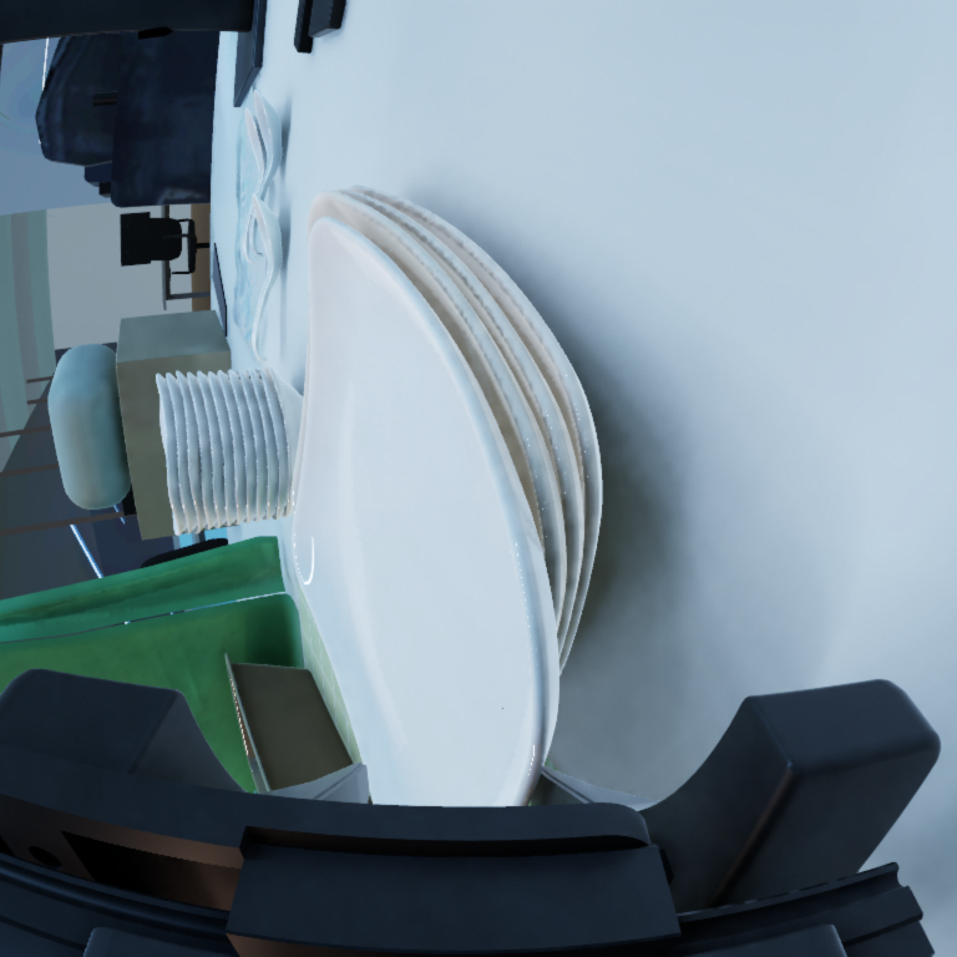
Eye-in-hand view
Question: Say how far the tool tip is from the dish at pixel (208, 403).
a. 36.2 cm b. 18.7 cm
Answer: a.

